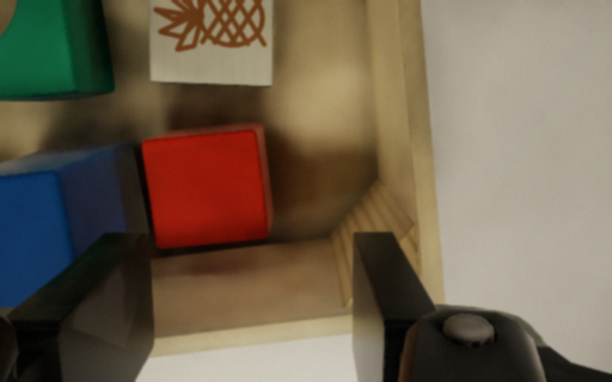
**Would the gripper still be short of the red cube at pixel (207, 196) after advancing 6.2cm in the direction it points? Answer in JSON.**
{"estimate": false}

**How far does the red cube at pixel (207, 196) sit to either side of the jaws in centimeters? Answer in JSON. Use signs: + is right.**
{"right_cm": -1.6}

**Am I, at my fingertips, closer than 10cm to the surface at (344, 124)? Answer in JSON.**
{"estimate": true}

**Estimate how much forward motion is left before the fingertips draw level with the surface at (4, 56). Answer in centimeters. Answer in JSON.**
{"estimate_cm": 5.0}

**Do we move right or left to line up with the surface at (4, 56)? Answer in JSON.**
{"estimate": "left"}

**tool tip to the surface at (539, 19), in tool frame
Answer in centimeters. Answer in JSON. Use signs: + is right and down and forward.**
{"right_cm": 7.9, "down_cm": -5.1, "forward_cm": 8.4}

